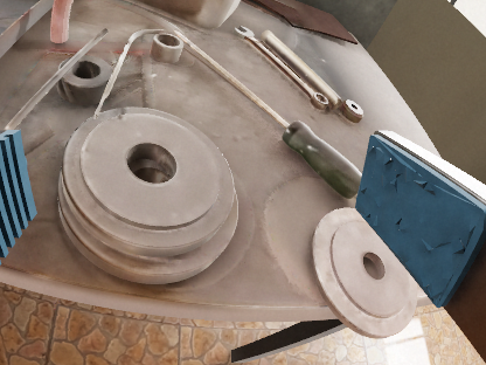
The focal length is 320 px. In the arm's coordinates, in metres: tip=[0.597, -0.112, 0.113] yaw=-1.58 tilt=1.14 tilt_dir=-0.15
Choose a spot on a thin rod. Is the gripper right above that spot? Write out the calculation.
Thin rod: at (33, 103)
Spot straight below the gripper: (131, 303)
Offset right in the image ≈ -0.079 m
Offset up in the image ≈ 0.097 m
Image right, in the arm's axes = (cos(yaw), sin(yaw)) = (cos(-1.58), sin(-1.58)) = (-0.009, -1.000)
Image up, in the arm's axes = (-sin(yaw), cos(yaw)) = (1.000, -0.009)
Move = offset right · image right + offset up · image up = -0.079 · (-0.009, -1.000) + 0.097 · (1.000, -0.009) = (0.098, 0.078) m
New position = tip + move = (0.597, -0.112) + (0.098, 0.078) = (0.695, -0.034) m
Length of the move = √(0.098² + 0.078²) = 0.125 m
Lined up (within 0.02 m)? 0.125 ≥ 0.02, so no
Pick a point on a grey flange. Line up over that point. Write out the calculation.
Grey flange: at (158, 138)
Spot straight below the gripper: (131, 303)
Offset right in the image ≈ 0.002 m
Offset up in the image ≈ 0.085 m
Image right, in the arm's axes = (cos(yaw), sin(yaw)) = (cos(-1.58), sin(-1.58)) = (-0.009, -1.000)
Image up, in the arm's axes = (-sin(yaw), cos(yaw)) = (1.000, -0.009)
Move = offset right · image right + offset up · image up = 0.002 · (-0.009, -1.000) + 0.085 · (1.000, -0.009) = (0.085, -0.003) m
New position = tip + move = (0.597, -0.112) + (0.085, -0.003) = (0.682, -0.115) m
Length of the move = √(0.085² + (-0.003)²) = 0.085 m
Lined up already (within 0.02 m)? 0.085 ≥ 0.02, so no
